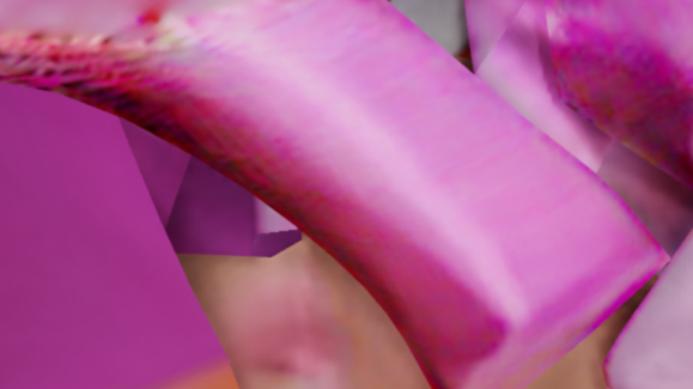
What's the depth to the magenta packet near x=480, y=249 in m? About 0.096 m.
From the viewpoint of this shot, is the spot at pixel x=95, y=117 under 0.04 m away? No.
How far does the camera sit from the spot at pixel x=222, y=138 in m? About 0.083 m.
Which is closer: the spot at pixel x=189, y=34, the spot at pixel x=421, y=205? The spot at pixel x=189, y=34.
What's the distance between the spot at pixel x=493, y=287 and the magenta packet near x=480, y=249 in m? About 0.006 m.
Find the depth of the spot at pixel x=174, y=134. [m] About 0.081 m.
